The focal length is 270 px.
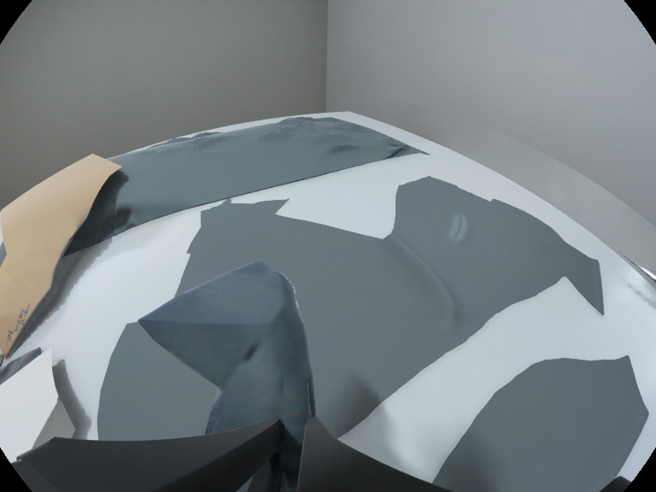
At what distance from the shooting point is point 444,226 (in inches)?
15.76

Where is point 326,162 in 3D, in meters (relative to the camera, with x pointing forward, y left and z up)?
(0.584, 0.003, 0.190)

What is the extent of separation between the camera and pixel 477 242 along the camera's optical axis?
370 millimetres

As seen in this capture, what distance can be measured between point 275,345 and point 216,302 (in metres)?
0.028

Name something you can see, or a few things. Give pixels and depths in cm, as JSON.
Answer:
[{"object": "spread grey fabric", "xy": [169, 184], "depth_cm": 45.8}]

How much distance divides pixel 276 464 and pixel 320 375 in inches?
6.36

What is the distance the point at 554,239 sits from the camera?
383 mm

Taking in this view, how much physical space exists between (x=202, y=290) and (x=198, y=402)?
0.529ft

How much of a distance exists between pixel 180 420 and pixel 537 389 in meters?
0.337

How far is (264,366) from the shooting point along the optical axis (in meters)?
0.082

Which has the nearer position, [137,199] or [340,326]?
[340,326]

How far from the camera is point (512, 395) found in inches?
7.17

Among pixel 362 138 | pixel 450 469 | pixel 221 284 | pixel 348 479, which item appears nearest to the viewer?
pixel 348 479

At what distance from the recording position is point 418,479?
0.023 meters

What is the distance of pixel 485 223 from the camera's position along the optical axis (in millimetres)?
414

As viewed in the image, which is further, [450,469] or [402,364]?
[402,364]

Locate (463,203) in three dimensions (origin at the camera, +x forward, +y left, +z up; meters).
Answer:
(0.466, -0.264, 0.082)

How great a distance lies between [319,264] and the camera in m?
0.328
